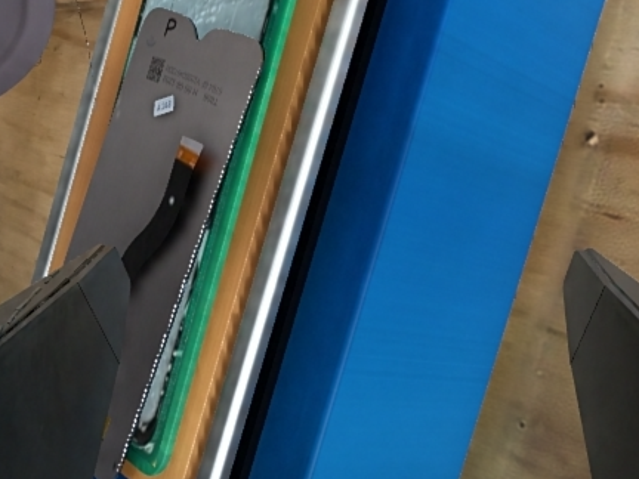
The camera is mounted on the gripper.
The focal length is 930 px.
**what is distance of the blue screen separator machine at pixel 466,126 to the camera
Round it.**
~0.30 meters.

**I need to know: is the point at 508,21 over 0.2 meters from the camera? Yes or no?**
Yes.

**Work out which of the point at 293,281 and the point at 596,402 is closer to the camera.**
The point at 596,402.

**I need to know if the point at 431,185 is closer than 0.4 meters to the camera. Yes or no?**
Yes.

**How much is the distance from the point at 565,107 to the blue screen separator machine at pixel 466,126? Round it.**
~0.06 meters.

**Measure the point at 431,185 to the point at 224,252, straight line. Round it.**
~0.07 meters.

